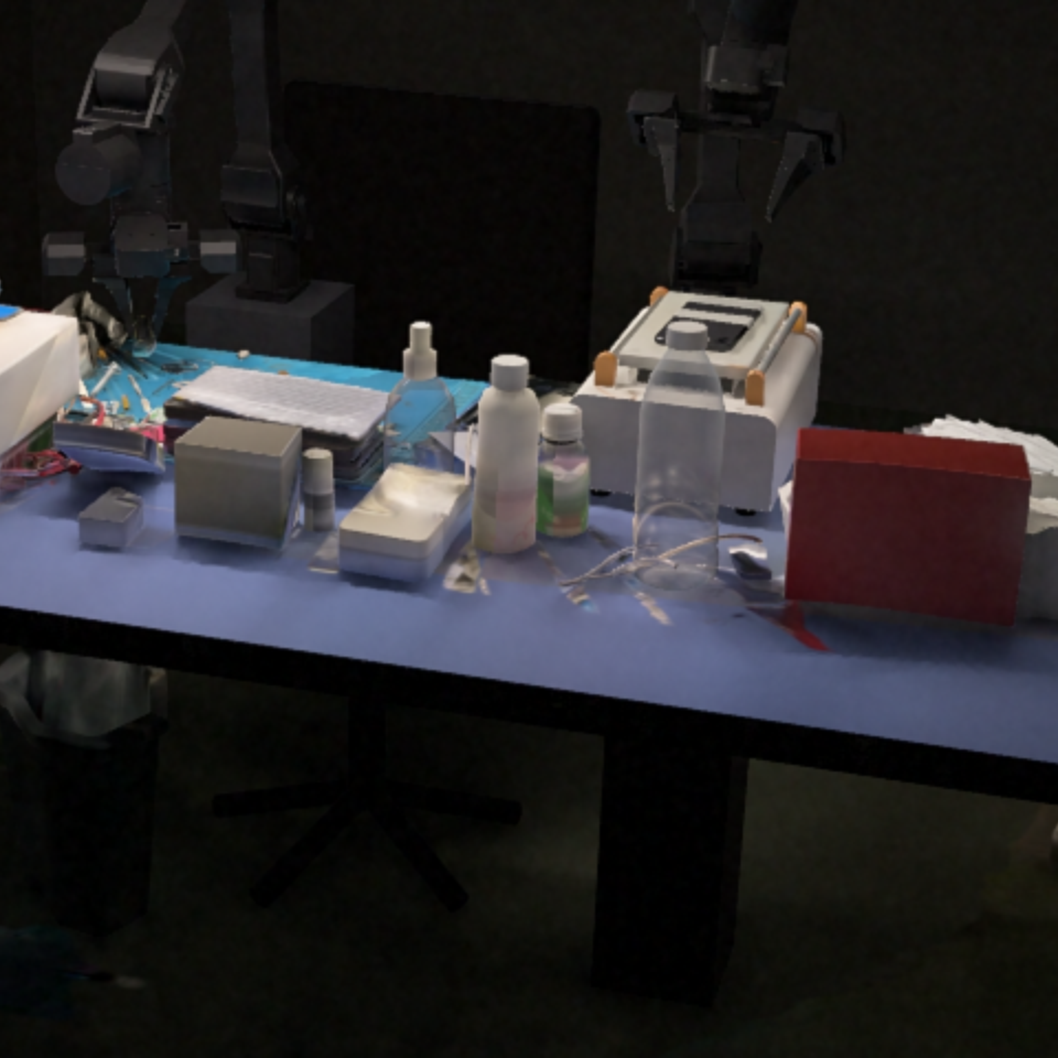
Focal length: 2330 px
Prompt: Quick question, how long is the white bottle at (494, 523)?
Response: 16 cm

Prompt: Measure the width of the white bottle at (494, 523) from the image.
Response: 5 cm

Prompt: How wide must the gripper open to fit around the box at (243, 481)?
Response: 10 cm

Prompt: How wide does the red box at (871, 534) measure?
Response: 17 cm

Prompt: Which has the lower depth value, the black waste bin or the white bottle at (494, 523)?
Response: the white bottle

